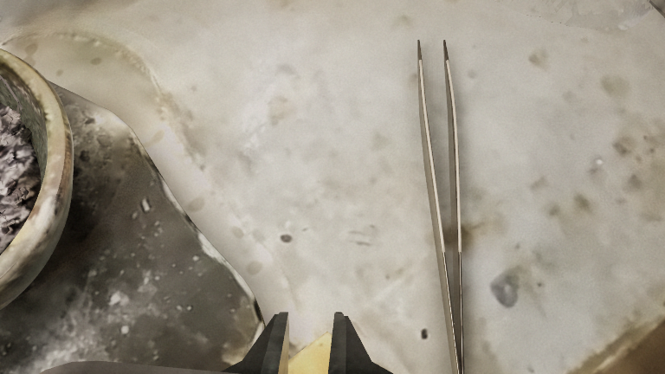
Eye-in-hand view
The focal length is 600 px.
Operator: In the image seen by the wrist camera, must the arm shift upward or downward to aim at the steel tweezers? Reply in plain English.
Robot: Going by the hand-eye camera, the hand must shift toward the steel tweezers down.
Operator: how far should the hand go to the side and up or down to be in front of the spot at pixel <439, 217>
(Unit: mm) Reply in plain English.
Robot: In the wrist camera view, aligning the jaws with the spot at pixel <439, 217> takes a move of 47 millimeters right and 1 millimeter up.
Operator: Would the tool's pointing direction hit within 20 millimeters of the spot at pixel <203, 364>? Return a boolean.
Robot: false
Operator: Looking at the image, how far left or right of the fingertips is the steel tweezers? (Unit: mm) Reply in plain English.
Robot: The side-to-side move that centers the gripper on the steel tweezers is 52 millimeters right.
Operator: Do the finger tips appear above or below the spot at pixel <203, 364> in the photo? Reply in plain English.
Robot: In the photo, the finger tips are above the spot at pixel <203, 364>.
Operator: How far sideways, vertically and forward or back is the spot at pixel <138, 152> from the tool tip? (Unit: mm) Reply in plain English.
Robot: The move that takes the tool tip to the spot at pixel <138, 152>, in its own frame, is 67 millimeters left, 26 millimeters up and 70 millimeters forward.
